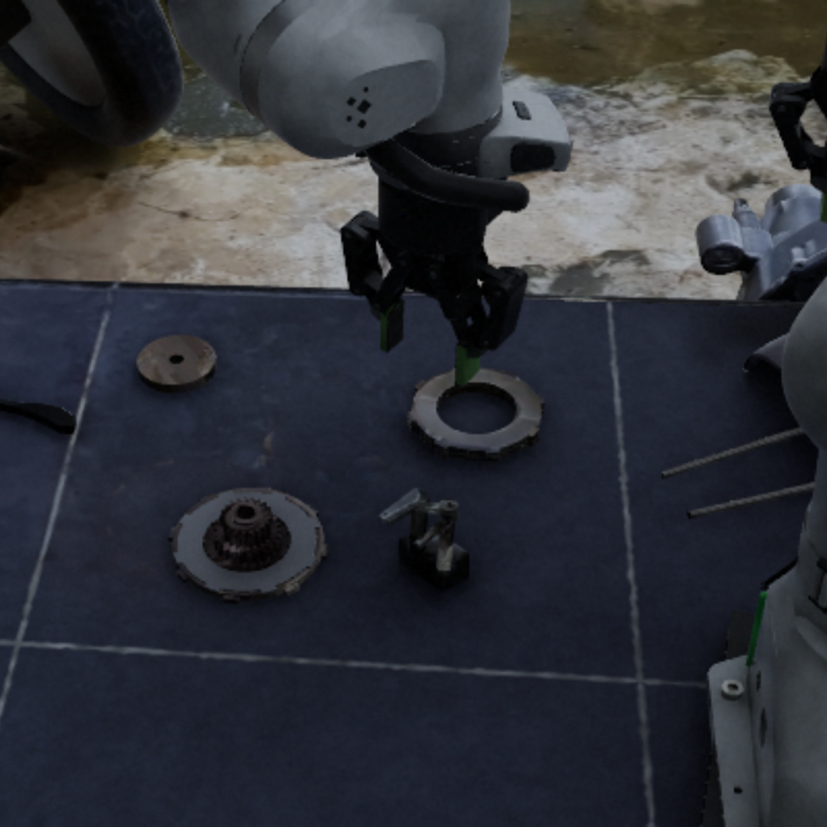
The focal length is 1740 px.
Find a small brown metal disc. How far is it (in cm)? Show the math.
Pixel: (197, 362)
Edge pixels: (136, 363), (217, 363)
Size in pixels = 217 - 136 = 81 px
Real size ~ 6.6 cm
Depth = focal length * real size / size in pixels = 1740 * 6.6 / 81 = 141.8 cm
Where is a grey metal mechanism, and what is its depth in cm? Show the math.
Pixel: (424, 559)
Edge pixels: (408, 492), (452, 584)
Size in pixels = sqrt((452 - 408)**2 + (584 - 492)**2) = 102 px
Real size ~ 7.2 cm
Depth = focal length * real size / size in pixels = 1740 * 7.2 / 102 = 122.8 cm
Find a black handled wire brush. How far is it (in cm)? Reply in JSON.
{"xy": [69, 426], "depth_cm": 135.7}
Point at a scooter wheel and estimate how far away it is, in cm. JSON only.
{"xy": [127, 87], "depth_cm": 176.8}
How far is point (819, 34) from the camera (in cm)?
209.5
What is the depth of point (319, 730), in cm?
112.7
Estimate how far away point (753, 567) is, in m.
1.211
